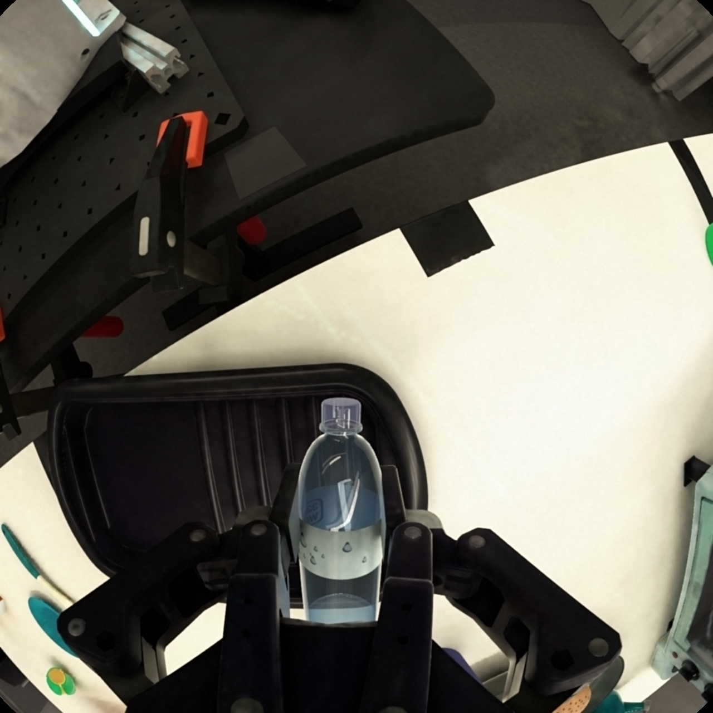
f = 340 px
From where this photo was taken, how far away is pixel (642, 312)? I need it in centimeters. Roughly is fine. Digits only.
20
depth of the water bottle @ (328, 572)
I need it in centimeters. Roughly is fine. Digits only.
11
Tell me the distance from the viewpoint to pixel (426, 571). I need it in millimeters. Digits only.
74
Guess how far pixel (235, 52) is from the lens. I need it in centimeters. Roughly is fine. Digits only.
16
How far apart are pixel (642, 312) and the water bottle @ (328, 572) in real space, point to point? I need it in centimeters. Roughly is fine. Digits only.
27
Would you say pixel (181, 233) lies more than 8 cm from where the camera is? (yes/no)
yes
